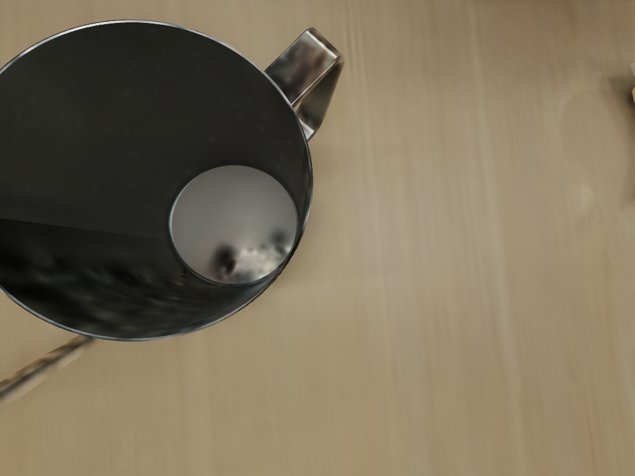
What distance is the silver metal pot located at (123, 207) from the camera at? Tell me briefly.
Close to 8.3 centimetres.

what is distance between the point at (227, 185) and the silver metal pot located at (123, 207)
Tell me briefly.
I get 4.9 centimetres.

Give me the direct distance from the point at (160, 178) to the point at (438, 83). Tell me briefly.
17.2 centimetres

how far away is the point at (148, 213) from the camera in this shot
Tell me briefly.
About 10.0 centimetres.

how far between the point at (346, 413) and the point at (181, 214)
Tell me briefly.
roughly 14.1 centimetres

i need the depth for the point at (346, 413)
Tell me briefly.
Close to 12.6 centimetres.

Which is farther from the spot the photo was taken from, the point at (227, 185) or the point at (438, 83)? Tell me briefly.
The point at (438, 83), by depth.

